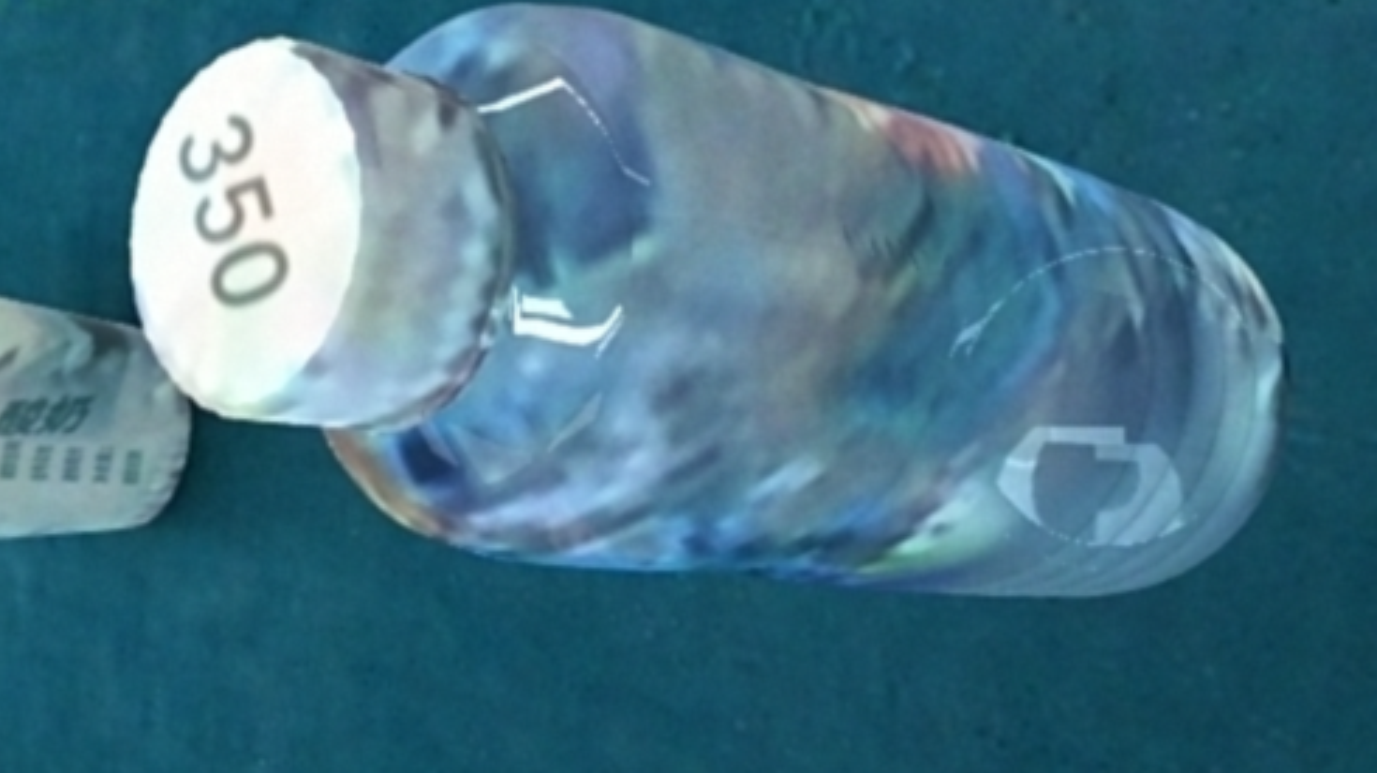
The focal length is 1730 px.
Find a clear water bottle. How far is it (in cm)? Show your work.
Position in the image: (1049, 344)
Endpoints: (777, 578), (863, 98)
Apparent span = √((863 − 777)² + (578 − 98)²) = 488 px
Actual span ≈ 5.5 cm
Depth = focal length × actual span / apparent span = 1730 × 5.5 / 488 = 19.5 cm
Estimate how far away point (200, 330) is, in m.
0.150
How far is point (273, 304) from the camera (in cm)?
14.4
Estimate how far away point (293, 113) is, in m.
0.144
